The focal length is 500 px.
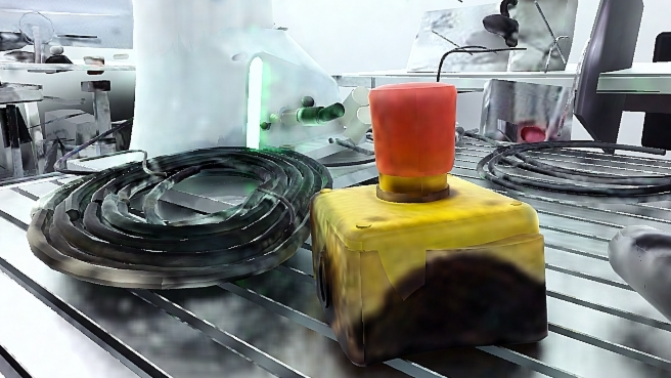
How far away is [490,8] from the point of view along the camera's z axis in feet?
2.631

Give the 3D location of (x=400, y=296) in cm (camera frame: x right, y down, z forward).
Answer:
(2.3, 3.8, 17.6)

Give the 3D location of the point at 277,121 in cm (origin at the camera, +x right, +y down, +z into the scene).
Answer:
(-4.6, -5.3, 39.2)

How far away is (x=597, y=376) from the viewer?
0.565ft

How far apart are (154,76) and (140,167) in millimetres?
87

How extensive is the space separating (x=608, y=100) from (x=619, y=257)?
0.544 meters

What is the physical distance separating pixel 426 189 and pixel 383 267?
0.041 meters

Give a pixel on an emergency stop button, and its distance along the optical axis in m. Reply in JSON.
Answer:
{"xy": [466, 269], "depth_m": 0.180}

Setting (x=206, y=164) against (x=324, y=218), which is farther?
(x=206, y=164)

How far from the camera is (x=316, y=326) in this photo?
21.1cm

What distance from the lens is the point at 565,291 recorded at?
0.233 meters

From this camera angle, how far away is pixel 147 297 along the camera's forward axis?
0.240 m

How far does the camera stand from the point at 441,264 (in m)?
0.178

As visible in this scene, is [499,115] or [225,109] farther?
[499,115]

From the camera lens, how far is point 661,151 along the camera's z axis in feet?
1.641

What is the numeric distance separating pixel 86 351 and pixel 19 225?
0.650 feet

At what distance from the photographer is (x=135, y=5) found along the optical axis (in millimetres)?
378

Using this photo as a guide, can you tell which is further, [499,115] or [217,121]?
[499,115]
